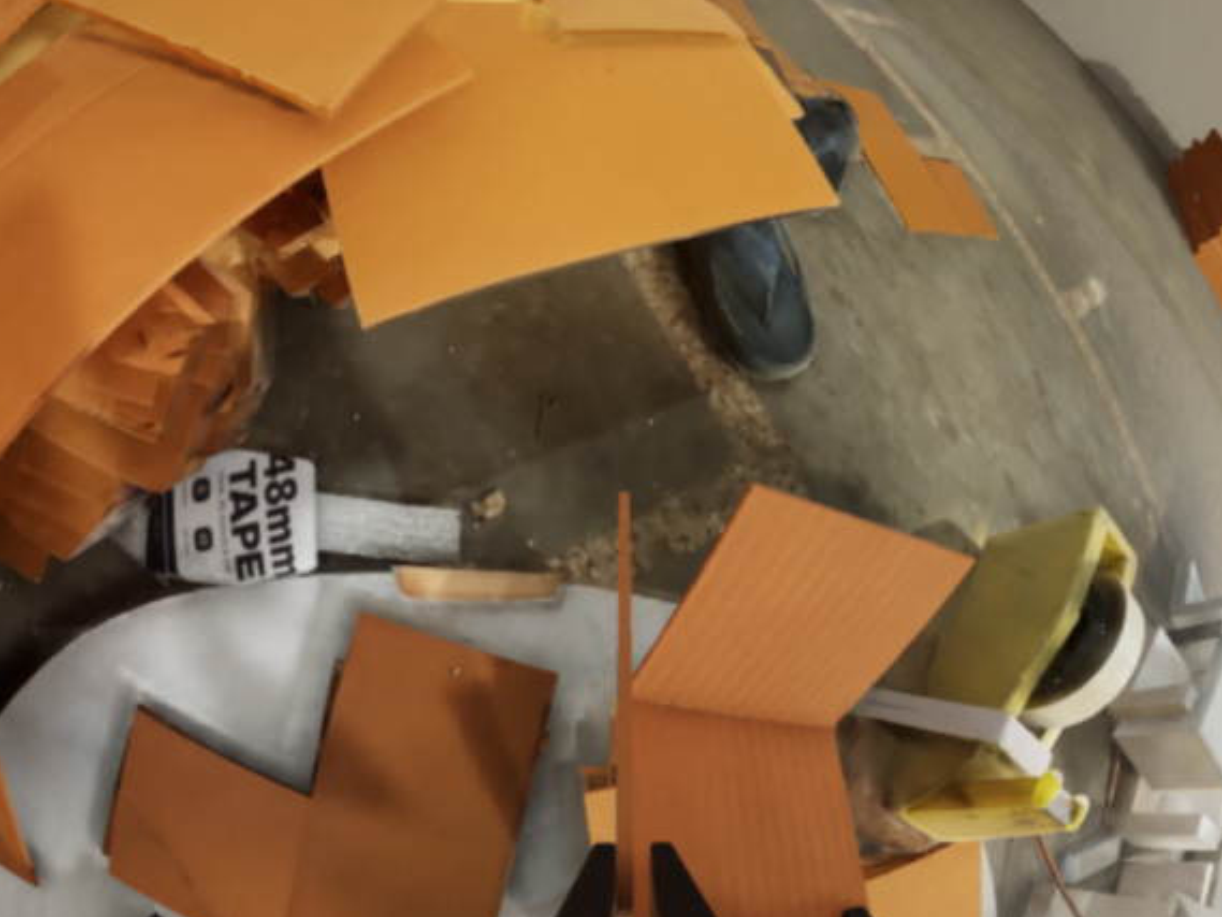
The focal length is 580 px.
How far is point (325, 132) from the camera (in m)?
0.224
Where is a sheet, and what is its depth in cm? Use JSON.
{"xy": [892, 155], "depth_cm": 75.7}
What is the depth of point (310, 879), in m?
0.255
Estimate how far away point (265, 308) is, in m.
0.368
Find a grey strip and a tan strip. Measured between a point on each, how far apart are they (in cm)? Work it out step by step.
Grey strip: at (353, 525), depth ~ 37.0 cm
Tan strip: at (533, 585), depth ~ 38.1 cm
Difference across the image ~ 13.1 cm
Depth difference = 38.1 - 37.0 = 1.1 cm
Distance = sqrt(difference across the image**2 + depth difference**2) = sqrt(13.1**2 + 1.1**2) = 13.1 cm
